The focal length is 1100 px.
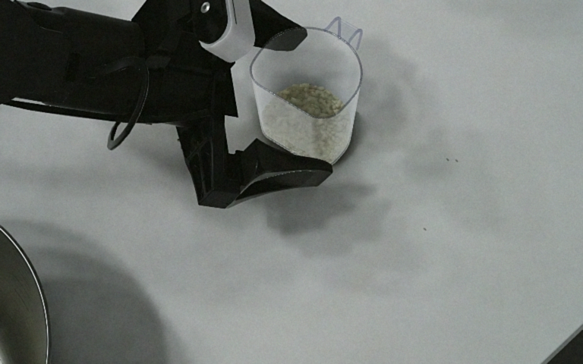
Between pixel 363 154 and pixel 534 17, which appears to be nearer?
pixel 363 154

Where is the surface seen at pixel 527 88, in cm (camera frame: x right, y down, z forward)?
(17.1, -6.8, 79.5)

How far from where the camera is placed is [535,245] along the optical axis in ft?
2.419

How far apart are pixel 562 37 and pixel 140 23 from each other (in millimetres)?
336

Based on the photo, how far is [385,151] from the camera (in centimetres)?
77.1

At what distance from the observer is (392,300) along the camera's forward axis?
2.359 feet

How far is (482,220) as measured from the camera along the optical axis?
2.448 feet

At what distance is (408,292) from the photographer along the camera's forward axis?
0.722 m

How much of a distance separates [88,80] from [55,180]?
0.554 ft

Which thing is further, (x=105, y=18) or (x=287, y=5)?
(x=287, y=5)

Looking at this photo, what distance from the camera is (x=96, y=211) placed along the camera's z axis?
749 mm

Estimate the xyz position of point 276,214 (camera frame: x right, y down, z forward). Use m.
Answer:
(-0.010, 0.022, 0.748)

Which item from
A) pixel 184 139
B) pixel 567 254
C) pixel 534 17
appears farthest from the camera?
pixel 534 17

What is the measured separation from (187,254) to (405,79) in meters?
0.206

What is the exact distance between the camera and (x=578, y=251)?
0.735 metres

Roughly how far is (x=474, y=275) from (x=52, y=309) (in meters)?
0.277

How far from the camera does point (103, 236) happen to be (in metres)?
0.741
